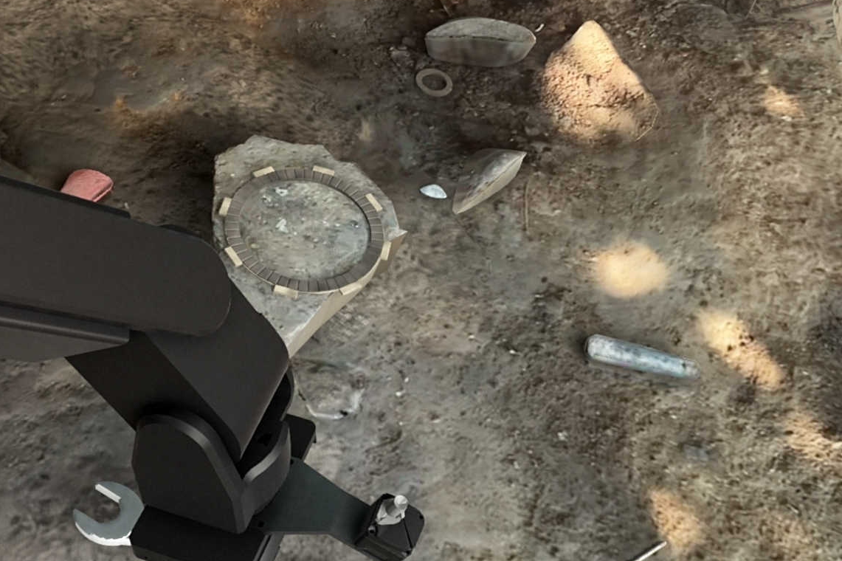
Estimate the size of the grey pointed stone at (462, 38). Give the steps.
Physical size ≈ 9.7 cm
Edges: (426, 33), (530, 49)
Size in pixels = √((530 - 426)² + (49 - 33)²) = 105 px
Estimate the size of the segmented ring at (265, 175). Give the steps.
Physical size ≈ 11.4 cm
Edges: (225, 234), (382, 227)
Size in pixels = √((382 - 225)² + (234 - 227)²) = 157 px
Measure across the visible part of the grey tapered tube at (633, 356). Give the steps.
Physical size ≈ 8.9 cm
Edges: (585, 344), (700, 373)
Size in pixels = √((700 - 585)² + (373 - 344)²) = 119 px
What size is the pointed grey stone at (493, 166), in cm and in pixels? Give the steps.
Physical size ≈ 6.6 cm
Edges: (454, 196), (515, 150)
Size in pixels = √((515 - 454)² + (196 - 150)²) = 76 px
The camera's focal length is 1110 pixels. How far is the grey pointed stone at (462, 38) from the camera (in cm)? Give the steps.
Distance from the camera = focal length · physical size / size in pixels = 1110 · 9.7 / 105 = 102.5 cm
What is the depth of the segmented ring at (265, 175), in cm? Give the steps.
Distance from the camera = focal length · physical size / size in pixels = 1110 · 11.4 / 157 = 80.6 cm
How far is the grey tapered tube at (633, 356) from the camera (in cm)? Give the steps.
Distance from the camera = focal length · physical size / size in pixels = 1110 · 8.9 / 119 = 83.0 cm
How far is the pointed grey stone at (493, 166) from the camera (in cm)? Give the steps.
Distance from the camera = focal length · physical size / size in pixels = 1110 · 6.6 / 76 = 96.4 cm
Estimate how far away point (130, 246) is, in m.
0.441
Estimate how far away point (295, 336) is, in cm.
74.6
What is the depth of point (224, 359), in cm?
49.1
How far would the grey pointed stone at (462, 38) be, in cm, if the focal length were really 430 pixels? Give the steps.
Distance from the camera = focal length · physical size / size in pixels = 430 · 9.7 / 105 = 39.7 cm
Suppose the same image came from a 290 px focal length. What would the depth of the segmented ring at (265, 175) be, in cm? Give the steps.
Distance from the camera = focal length · physical size / size in pixels = 290 · 11.4 / 157 = 21.1 cm
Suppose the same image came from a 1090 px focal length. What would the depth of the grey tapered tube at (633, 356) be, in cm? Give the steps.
Distance from the camera = focal length · physical size / size in pixels = 1090 · 8.9 / 119 = 81.5 cm
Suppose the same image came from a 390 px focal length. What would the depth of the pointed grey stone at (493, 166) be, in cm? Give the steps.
Distance from the camera = focal length · physical size / size in pixels = 390 · 6.6 / 76 = 33.9 cm
